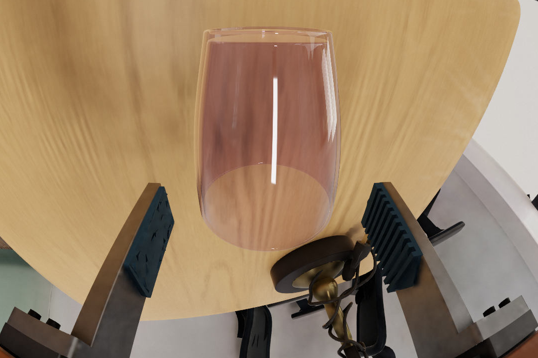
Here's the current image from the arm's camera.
> What's the distance between the gripper's fingertips and the point at [261, 1] in cm? A rough figure will do. Don't use digits.
Ten centimetres.
> Looking at the image, is the table lamp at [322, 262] situated on the gripper's left or right?
Right.
> Forward distance along the tool axis, fingertips to the table lamp in cm? A rough figure will do. Don't use digits.
Ten centimetres.
> Give the straight-line distance between the point at [347, 204] and the tool tip. Give it in cm. A rough figure will do. Don't use digits.
Eighteen centimetres.
> Which direction, up or down in its own view, must the hand go to point right at the table lamp?
Down.
> What lateral offset separates the point at [45, 62] from the gripper's fingertips in cm? A rough figure will do. Don't use digits.
Twelve centimetres left.
> Along the approach axis, how far is the point at [45, 62] ahead of the jaws in cm? A rough figure will do. Don't use digits.
Three centimetres.
